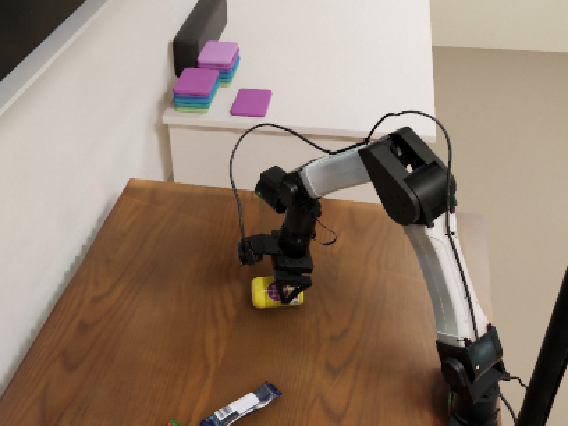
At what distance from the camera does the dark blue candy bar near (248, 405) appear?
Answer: 124 centimeters
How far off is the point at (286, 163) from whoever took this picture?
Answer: 208 centimeters
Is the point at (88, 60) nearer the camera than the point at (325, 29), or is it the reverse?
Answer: the point at (88, 60)
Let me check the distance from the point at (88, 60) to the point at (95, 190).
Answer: 31 centimeters
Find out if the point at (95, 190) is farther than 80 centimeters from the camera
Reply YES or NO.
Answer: YES
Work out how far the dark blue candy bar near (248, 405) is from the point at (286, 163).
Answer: 96 centimeters
